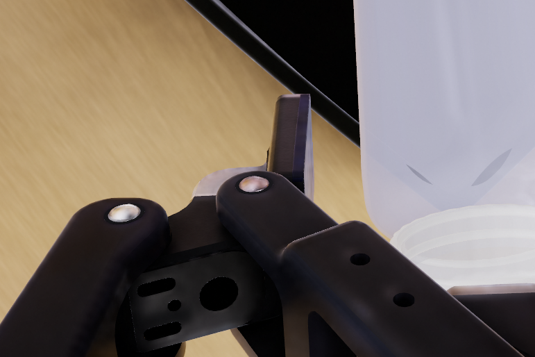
> So if I just push forward from here, do I pass within 4cm of the surface at (182, 3)?
A) Yes B) No
B
> Which way, and how far, should the hand shift sideways to be centered on the surface at (8, 139)?
A) 14.1cm to the left B) 14.1cm to the right
A
> How far forward of the tool tip is the surface at (8, 139), along the tool axis?
A) 40.0cm B) 18.3cm C) 3.9cm D) 8.4cm
D
> How far is the surface at (98, 42) from where the fingertips are?
A) 9.1cm B) 14.8cm
B
